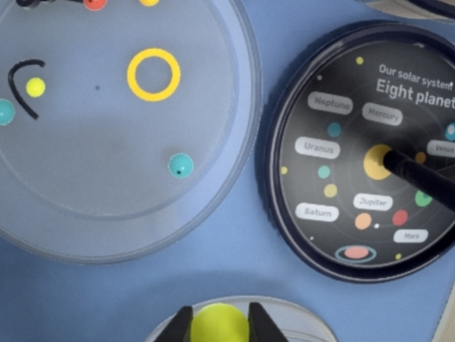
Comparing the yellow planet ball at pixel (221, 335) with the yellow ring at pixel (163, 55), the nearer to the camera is the yellow planet ball.
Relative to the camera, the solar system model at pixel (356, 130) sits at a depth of 155 mm.
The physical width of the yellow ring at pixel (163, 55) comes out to 21 mm.
